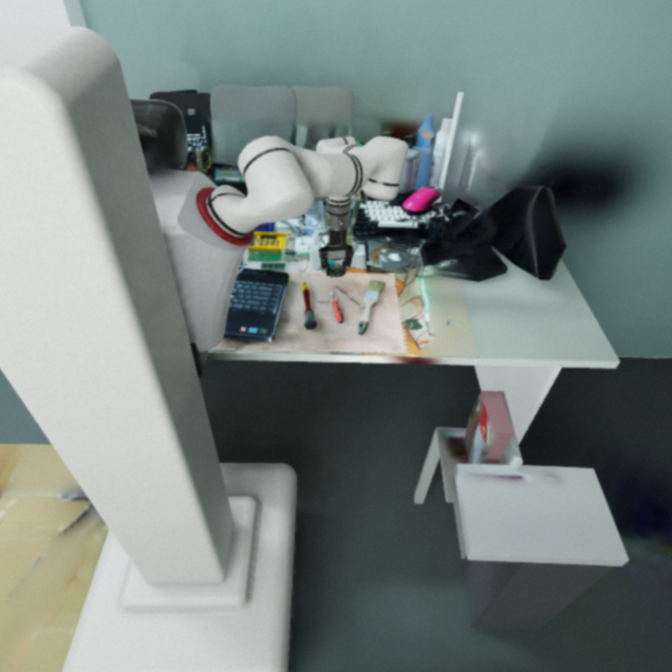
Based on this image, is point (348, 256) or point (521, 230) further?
point (521, 230)

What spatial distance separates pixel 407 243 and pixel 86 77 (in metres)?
1.073

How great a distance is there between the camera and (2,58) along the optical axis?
1.235 ft

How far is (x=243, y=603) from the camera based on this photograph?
45.94 inches

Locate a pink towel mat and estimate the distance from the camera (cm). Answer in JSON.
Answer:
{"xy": [298, 337], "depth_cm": 115.3}

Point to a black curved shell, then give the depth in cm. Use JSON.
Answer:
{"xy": [518, 225], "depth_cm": 137.1}

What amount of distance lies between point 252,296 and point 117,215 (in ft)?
2.381

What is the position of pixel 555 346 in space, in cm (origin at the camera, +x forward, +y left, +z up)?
(117.2, -54.4, -2.4)

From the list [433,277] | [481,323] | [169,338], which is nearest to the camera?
[169,338]

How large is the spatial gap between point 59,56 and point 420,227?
111.3 cm

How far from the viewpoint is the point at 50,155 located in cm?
40.2

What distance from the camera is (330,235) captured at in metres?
1.162

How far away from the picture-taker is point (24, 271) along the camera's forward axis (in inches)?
19.31

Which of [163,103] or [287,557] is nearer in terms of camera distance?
[163,103]

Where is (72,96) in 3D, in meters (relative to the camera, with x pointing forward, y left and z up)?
(0.391, 0.221, 0.201)

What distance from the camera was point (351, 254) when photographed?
1.217 m

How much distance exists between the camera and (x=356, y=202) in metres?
1.503

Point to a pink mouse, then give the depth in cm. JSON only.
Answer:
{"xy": [410, 204], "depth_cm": 140.9}

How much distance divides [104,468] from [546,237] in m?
1.141

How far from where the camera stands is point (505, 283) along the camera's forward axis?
4.379 feet
